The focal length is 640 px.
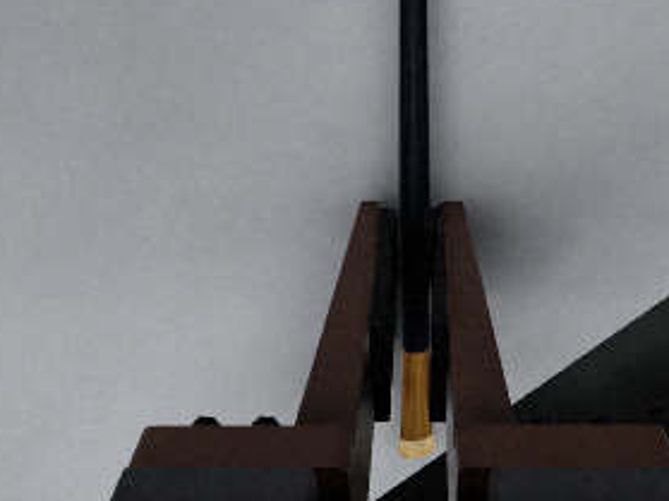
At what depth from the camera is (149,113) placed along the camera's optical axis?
0.447ft

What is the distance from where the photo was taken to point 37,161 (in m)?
0.15

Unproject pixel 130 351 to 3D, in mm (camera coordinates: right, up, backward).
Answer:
(-51, -25, -182)

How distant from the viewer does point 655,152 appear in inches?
4.96

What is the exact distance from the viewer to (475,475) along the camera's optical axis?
0.266ft

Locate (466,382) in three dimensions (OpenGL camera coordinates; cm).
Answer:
(2.1, -1.9, -9.7)

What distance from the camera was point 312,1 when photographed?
117 millimetres

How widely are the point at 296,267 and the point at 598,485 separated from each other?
3.70 inches

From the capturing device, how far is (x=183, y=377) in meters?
0.19

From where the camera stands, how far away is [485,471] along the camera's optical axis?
0.08 m

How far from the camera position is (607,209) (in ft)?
0.45

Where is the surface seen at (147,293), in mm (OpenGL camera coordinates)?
(-44, -9, -168)

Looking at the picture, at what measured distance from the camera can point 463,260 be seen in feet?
0.39
